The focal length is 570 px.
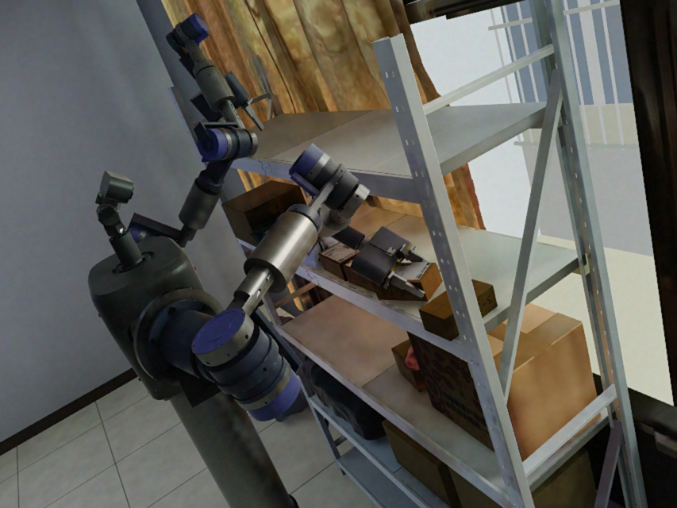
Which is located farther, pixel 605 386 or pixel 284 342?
pixel 605 386

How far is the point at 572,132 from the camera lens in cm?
115.6

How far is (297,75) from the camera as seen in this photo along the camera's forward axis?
208.8 cm

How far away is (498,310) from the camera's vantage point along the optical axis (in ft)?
4.04

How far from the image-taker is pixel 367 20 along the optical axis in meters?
1.58

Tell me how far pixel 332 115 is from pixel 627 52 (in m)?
0.99

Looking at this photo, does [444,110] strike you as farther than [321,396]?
No

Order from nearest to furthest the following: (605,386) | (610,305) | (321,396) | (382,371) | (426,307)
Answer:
(426,307) < (610,305) < (605,386) < (382,371) < (321,396)

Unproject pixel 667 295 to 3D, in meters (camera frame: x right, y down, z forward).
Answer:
(0.789, 0.100, 1.361)

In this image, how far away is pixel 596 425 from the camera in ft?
4.85

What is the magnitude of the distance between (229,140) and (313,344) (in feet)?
3.71

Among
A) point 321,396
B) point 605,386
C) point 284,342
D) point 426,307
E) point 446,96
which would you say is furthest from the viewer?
point 321,396

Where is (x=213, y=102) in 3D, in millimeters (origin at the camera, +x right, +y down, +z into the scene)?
(-325, -392, 1489)

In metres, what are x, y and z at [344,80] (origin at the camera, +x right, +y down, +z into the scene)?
(0.021, -0.564, 1.859)

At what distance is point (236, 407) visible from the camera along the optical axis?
4.292ft

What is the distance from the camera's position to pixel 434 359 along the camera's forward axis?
1.57 metres

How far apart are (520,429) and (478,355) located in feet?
1.12

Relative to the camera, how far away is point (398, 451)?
2066mm

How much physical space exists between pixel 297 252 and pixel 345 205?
0.18 meters

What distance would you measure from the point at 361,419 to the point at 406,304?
3.183 ft

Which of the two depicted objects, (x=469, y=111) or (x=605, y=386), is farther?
(x=605, y=386)

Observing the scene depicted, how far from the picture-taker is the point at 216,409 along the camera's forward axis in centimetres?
126.6

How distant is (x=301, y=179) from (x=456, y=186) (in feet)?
2.35
